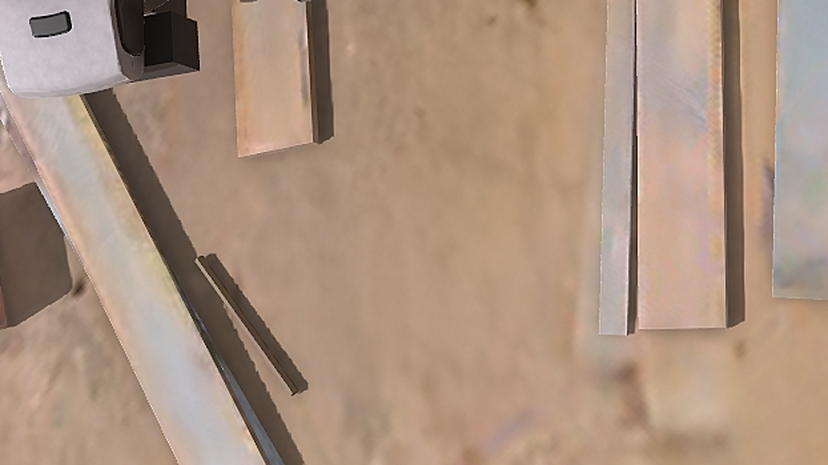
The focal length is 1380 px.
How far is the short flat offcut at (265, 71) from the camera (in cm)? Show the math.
Actual size ≈ 5.3 cm
Edges: (234, 73), (315, 70)
Apparent size = sqrt((315 - 234)^2 + (73 - 70)^2) = 81 px
Distance = focal length * actual size / apparent size = 1380 * 5.3 / 81 = 90.3 cm
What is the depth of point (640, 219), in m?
0.765
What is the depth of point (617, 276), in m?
0.767
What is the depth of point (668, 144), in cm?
76.8
